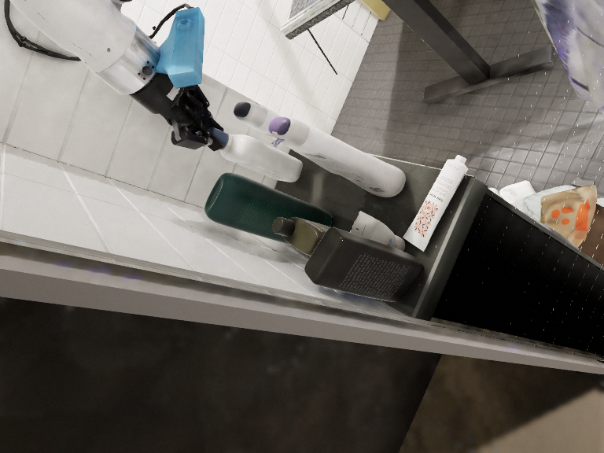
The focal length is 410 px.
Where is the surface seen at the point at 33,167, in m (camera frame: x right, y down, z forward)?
(-0.350, -0.077, 0.537)

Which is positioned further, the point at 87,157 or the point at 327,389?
the point at 327,389

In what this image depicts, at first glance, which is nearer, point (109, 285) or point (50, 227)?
point (109, 285)

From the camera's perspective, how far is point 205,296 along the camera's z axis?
35.4cm

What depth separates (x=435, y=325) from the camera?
59.3 cm

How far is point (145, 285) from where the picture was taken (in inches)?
12.68

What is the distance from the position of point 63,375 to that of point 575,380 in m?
1.35

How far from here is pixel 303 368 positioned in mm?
1147

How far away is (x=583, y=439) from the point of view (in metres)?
1.17

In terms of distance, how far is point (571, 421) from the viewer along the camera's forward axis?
1.21 meters

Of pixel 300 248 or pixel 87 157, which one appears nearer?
pixel 300 248

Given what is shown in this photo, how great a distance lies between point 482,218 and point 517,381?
1.00 m

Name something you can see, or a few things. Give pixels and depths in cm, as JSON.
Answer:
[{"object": "white pump bottle", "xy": [278, 167], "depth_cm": 76.2}, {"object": "white lotion bottle", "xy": [325, 147], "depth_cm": 52.9}, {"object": "black shower gel bottle", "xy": [384, 270], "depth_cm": 52.5}, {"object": "white tube", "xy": [436, 204], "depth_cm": 55.6}]

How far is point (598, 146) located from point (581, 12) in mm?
779

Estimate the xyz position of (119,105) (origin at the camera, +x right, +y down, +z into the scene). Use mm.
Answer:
(-306, -203, 693)

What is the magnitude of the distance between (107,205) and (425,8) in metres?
1.25

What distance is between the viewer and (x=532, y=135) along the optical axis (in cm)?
146.4

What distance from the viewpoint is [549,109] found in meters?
1.45
